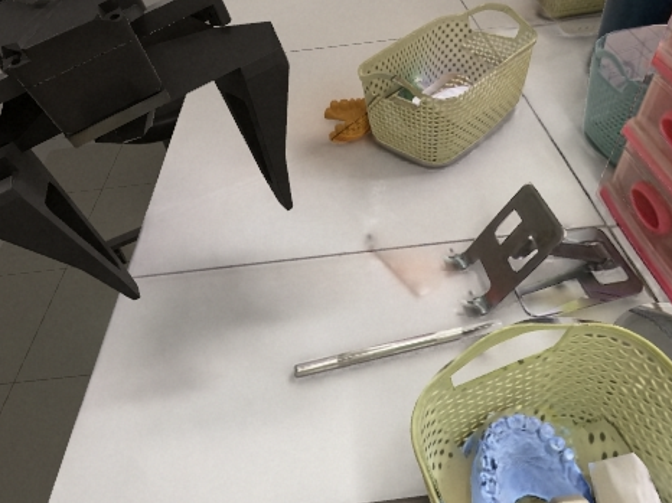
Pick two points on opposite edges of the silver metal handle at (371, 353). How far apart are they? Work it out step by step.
True size ≈ 14.3 cm
Opposite edges: (294, 371), (501, 324)
Size in pixels = √((501 - 294)² + (371 - 324)²) = 212 px
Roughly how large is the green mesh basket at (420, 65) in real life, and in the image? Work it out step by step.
True size ≈ 18.7 cm
Opposite edges: (372, 132), (536, 31)
Size in pixels = √((536 - 372)² + (132 - 31)²) = 193 px
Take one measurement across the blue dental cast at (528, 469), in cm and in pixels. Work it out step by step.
True size ≈ 5.5 cm
Opposite edges: (471, 493), (572, 452)
Size in pixels = √((572 - 471)² + (493 - 452)²) = 109 px
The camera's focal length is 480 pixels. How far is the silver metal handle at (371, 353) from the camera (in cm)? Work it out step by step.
Distance from the camera = focal length × true size / size in pixels = 480 × 14.3 / 212 = 32.4 cm
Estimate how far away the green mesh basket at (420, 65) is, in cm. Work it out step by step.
Distance from the camera = focal length × true size / size in pixels = 480 × 18.7 / 193 = 46.5 cm
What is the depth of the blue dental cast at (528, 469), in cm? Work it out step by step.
Distance from the camera = focal length × true size / size in pixels = 480 × 5.5 / 109 = 24.2 cm
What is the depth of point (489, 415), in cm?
25.6
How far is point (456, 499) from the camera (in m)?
0.255
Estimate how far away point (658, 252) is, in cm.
33.4
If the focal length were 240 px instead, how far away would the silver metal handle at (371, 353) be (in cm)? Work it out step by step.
Distance from the camera = focal length × true size / size in pixels = 240 × 14.3 / 212 = 16.2 cm
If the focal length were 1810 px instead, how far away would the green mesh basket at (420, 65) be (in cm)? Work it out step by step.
Distance from the camera = focal length × true size / size in pixels = 1810 × 18.7 / 193 = 175.4 cm
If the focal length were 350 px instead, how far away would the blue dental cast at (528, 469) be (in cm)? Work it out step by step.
Distance from the camera = focal length × true size / size in pixels = 350 × 5.5 / 109 = 17.7 cm
